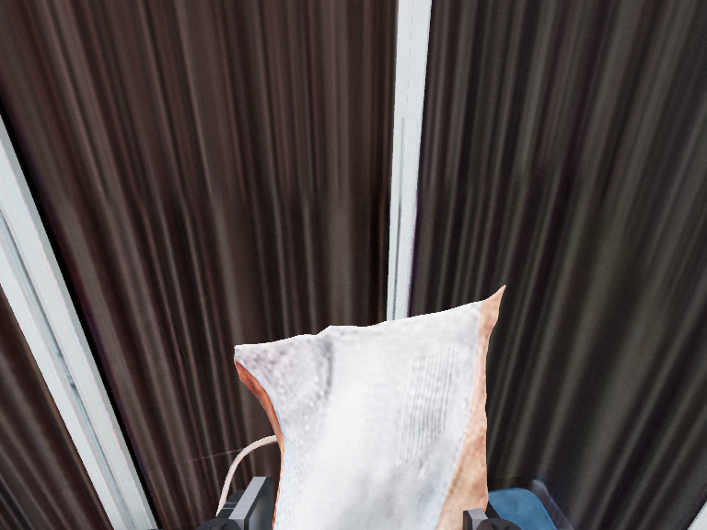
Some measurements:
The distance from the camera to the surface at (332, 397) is 13.6cm.
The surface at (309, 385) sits 14.1cm from the camera.
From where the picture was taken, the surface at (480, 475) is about 13.9cm away.
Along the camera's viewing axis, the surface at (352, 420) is 13.1cm out.
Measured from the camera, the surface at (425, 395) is 12.9cm away.
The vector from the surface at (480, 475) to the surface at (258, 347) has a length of 8.5cm.
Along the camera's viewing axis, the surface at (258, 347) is 14.6cm out.
